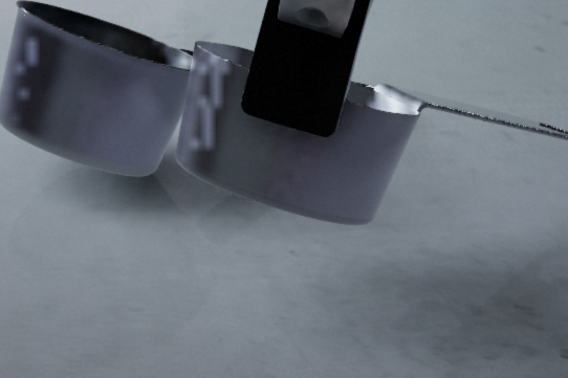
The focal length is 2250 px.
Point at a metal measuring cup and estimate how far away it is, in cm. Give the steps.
Pixel: (126, 88)
Edges: (6, 63), (179, 121)
Apparent size = √((179 - 6)² + (121 - 63)²) = 182 px
Real size ≈ 4.8 cm
Distance = focal length × real size / apparent size = 2250 × 4.8 / 182 = 59.3 cm
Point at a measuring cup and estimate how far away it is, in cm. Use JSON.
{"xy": [323, 179], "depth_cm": 50.6}
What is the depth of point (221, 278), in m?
0.55
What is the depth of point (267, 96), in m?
0.50
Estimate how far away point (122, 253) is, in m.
0.57
